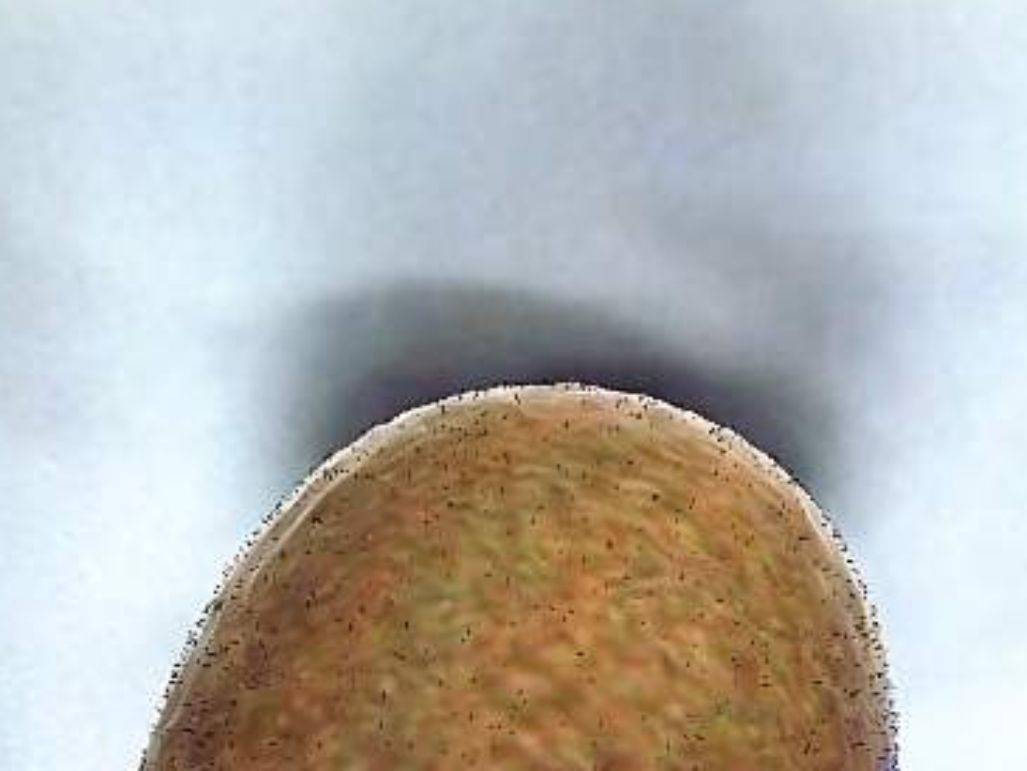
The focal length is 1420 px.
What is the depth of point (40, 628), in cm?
12.8
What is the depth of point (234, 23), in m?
0.097
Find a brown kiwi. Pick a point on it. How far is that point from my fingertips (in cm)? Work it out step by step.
Where the fingertips would meet: pixel (554, 732), depth: about 10.6 cm
Brown kiwi: pixel (552, 651), depth: about 7.9 cm
Forward = object depth - fingertip depth = 7.9 - 10.6 = -2.7 cm
Right of the fingertips: about 0.2 cm
Down from the fingertips: about -1.2 cm
Straight-line distance = sqrt(forward^2 + right^2 + down^2) = sqrt((-2.7)^2 + 0.2^2 + (-1.2)^2) = 3.0 cm
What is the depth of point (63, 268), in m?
0.107
